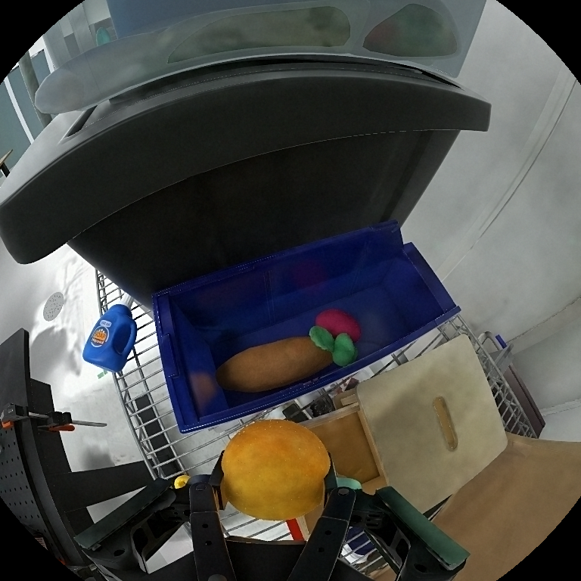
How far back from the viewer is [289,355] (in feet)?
0.83

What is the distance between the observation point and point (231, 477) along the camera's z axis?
0.10m

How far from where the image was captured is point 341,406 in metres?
0.28

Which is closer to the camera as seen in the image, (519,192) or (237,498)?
(237,498)

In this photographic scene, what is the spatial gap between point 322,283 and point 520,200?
0.73m

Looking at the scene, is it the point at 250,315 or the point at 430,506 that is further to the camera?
the point at 250,315

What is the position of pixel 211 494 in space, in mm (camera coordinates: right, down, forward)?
(-36, 93, 81)

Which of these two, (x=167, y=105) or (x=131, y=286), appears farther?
(x=131, y=286)

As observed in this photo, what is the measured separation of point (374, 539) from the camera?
0.231ft

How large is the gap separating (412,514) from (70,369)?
5.117 feet

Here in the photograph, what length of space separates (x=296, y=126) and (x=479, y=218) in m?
0.85

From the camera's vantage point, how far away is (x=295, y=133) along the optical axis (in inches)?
4.67

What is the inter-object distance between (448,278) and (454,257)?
0.375 ft

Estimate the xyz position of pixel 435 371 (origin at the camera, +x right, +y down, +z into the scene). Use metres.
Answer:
(0.144, 0.081, 0.205)

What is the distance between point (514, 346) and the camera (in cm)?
68.5

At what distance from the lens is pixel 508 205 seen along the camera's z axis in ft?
1.72

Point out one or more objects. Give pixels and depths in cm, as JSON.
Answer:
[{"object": "blue toy bottle", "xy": [104, 352], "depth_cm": 25.8}, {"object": "orange round plush toy", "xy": [265, 481], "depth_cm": 9.1}, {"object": "brown elongated toy", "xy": [293, 361], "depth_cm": 25.2}, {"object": "crimson toy", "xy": [329, 329], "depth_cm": 28.7}]

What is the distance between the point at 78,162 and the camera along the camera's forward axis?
0.07 meters
